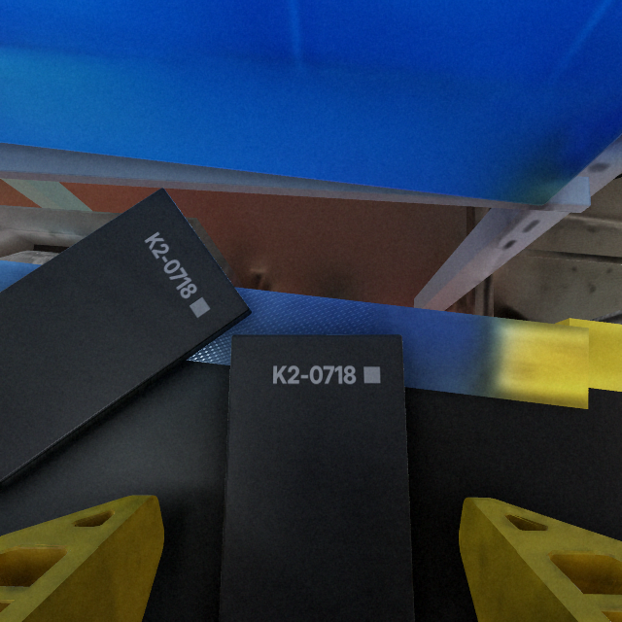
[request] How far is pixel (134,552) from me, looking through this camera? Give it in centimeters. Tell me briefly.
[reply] From the viewpoint of this photo, pixel (134,552) is 8 centimeters away.
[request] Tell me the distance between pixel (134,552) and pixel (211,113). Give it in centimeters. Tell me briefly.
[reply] A string stretched from pixel (134,552) to pixel (211,113) would measure 26 centimeters.
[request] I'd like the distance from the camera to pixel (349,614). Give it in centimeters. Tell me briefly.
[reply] The distance from the camera to pixel (349,614) is 10 centimeters.
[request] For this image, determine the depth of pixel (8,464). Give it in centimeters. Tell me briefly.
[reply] Pixel (8,464) is at a depth of 11 centimeters.
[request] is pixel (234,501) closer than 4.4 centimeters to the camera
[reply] No
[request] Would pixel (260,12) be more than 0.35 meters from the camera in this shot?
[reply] No
